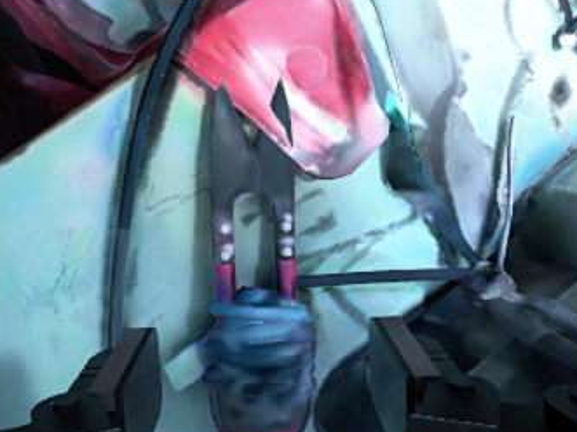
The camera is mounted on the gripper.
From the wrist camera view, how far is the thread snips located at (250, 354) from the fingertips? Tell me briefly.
The thread snips located at (250, 354) is 1.2 inches away.
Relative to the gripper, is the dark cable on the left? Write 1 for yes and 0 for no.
1
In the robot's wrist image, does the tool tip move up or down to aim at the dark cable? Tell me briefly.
Head up to aim at the dark cable.
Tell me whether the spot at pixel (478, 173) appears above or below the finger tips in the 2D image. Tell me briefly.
The spot at pixel (478, 173) appears above the finger tips in the 2D image.
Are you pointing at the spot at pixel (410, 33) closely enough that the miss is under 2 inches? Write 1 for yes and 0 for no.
0
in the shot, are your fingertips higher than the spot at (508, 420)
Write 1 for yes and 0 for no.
1.
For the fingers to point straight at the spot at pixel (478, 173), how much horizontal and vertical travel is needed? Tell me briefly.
Jog 2.9 inches to the right and 1.6 inches up.
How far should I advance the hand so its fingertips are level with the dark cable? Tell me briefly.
The dark cable: 1.4 inches.
